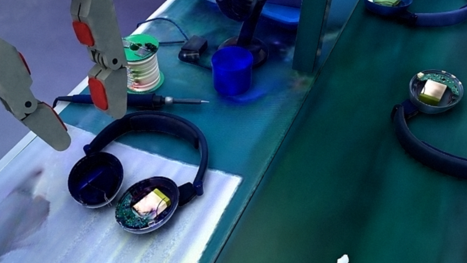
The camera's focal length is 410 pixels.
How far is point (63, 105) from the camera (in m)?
0.636
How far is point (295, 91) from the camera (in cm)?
61.1
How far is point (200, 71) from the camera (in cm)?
66.1
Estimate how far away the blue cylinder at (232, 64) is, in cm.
61.9
